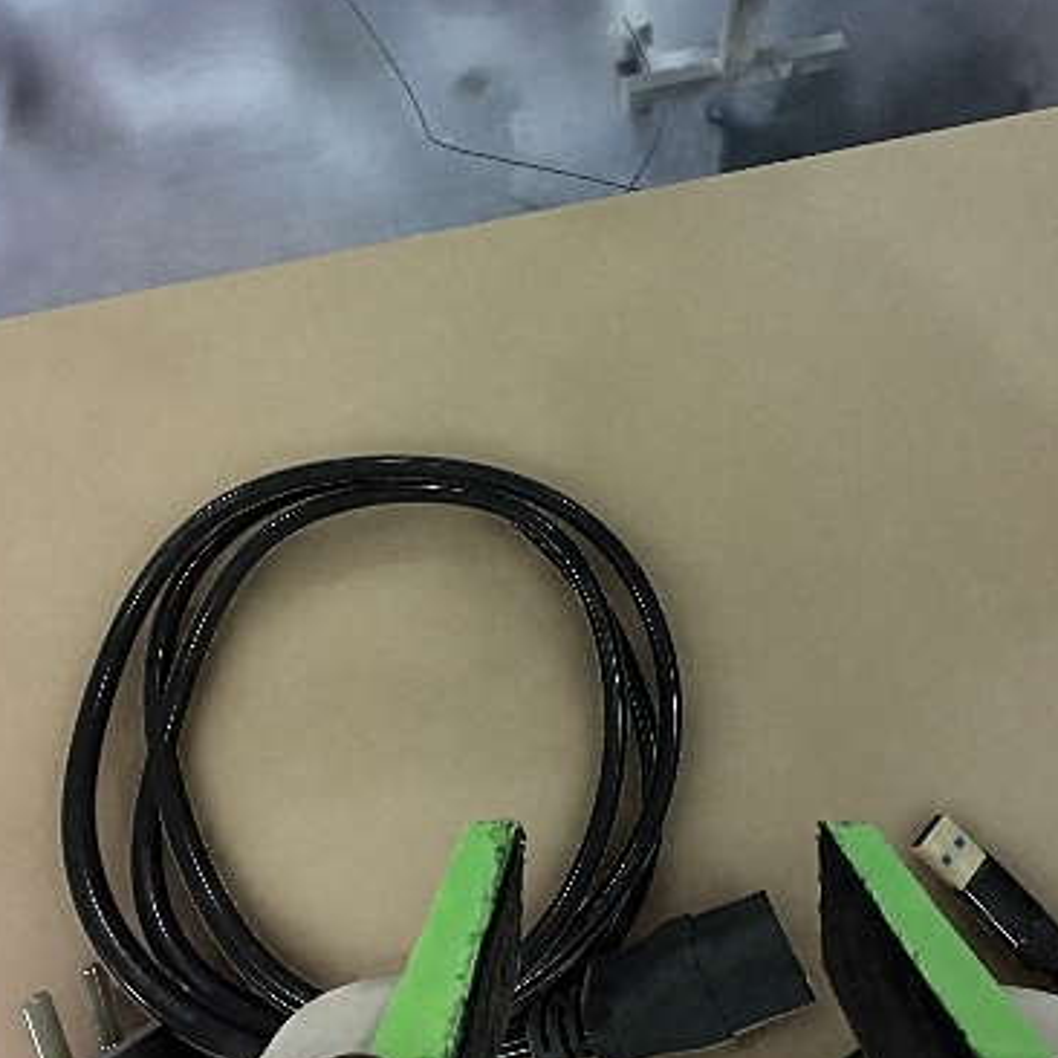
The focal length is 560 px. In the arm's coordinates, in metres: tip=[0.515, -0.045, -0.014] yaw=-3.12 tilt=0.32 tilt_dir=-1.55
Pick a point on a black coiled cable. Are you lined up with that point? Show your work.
Black coiled cable: at (666, 1007)
Spot straight below the gripper: (645, 804)
Gap right in the picture ≈ 0.003 m
Gap up in the picture ≈ -0.038 m
Picture right, in the arm's axes = (cos(yaw), sin(yaw)) = (cos(-3.12), sin(-3.12)) = (-1.000, -0.022)
Picture up, in the arm's axes = (-sin(yaw), cos(yaw)) = (0.022, -1.000)
Move = gap right × picture right + gap up × picture up = 0.003 × (-1.000, -0.022) + (-0.038) × (0.022, -1.000) = (-0.004, 0.038) m
Goal = tip + move = (0.515, -0.045) + (-0.004, 0.038) = (0.511, -0.007) m
Distance to move = √((-0.004)² + 0.038²) = 0.038 m
Lined up (within 0.02 m)? 0.038 ≥ 0.02, so no
